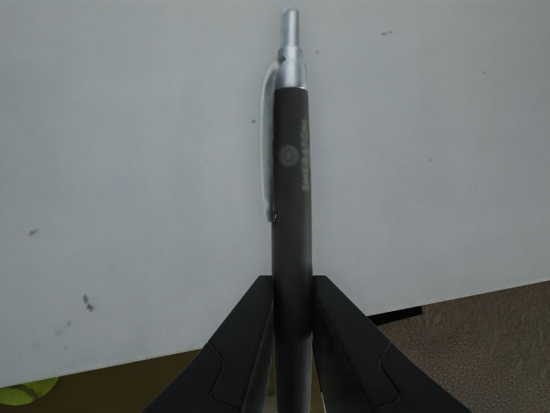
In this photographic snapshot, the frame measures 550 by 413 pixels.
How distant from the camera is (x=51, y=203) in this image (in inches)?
6.41

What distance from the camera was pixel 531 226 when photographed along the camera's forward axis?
0.541 feet

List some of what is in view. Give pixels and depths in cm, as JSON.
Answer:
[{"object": "pen", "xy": [291, 165], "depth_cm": 10.4}]

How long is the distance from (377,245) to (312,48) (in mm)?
88

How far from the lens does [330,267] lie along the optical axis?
165mm

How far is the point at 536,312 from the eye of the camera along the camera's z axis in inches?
41.15

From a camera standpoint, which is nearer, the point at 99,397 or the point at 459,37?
the point at 459,37

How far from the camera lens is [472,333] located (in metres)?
1.046

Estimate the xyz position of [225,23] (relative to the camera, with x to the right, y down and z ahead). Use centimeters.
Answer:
(-2.1, -7.7, 16.1)

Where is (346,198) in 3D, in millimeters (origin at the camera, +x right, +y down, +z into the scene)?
(31, -3, 164)

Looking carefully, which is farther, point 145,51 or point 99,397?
point 99,397

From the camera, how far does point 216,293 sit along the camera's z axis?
0.165 m

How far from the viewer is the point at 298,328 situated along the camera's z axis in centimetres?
10.4

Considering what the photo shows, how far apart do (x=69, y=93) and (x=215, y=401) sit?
0.148m

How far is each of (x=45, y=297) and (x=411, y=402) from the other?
0.159m

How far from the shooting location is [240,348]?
0.075 m

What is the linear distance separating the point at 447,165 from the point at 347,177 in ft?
0.141
